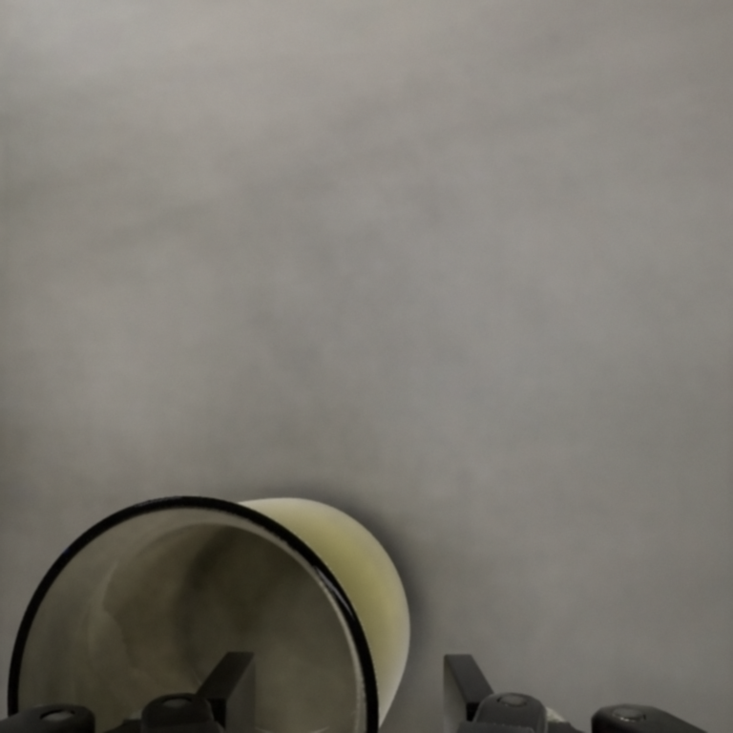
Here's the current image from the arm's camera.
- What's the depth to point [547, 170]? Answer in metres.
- Approximately 0.247 m.
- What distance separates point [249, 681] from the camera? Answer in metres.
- Approximately 0.154 m.
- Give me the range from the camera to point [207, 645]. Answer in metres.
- Approximately 0.241 m.
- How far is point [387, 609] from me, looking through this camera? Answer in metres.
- Approximately 0.199 m.
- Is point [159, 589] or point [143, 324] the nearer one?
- Point [159, 589].
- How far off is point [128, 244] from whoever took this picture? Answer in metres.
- Approximately 0.281 m.
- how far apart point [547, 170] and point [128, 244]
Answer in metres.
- Approximately 0.169 m.
